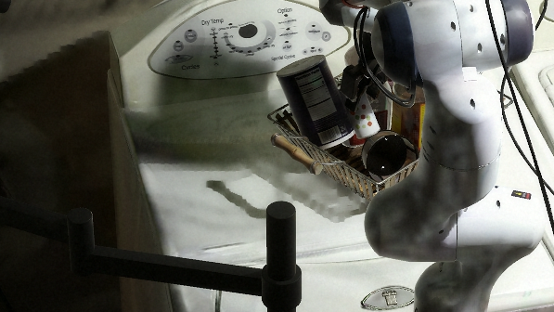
<question>How far into the scene is the point at (x=331, y=132), counting from the camera, in metres?</question>
<answer>3.62</answer>
<question>camera to the point at (x=65, y=287) longer than camera to the point at (x=310, y=43)? True or false?</question>
<answer>true</answer>
<question>How far is the point at (x=153, y=213) from where the picture was taken, in metres?</question>
<answer>3.61</answer>
<question>Would the point at (x=119, y=9) be farther from the viewpoint than the point at (x=473, y=79)? True or false?</question>
<answer>true</answer>
<question>How far apart, point to point, are the point at (x=331, y=132) and the point at (x=277, y=126), in metres?</question>
<answer>0.09</answer>
<question>So how far away from us is the point at (x=277, y=126) in this picture, in metres?</question>
<answer>3.65</answer>
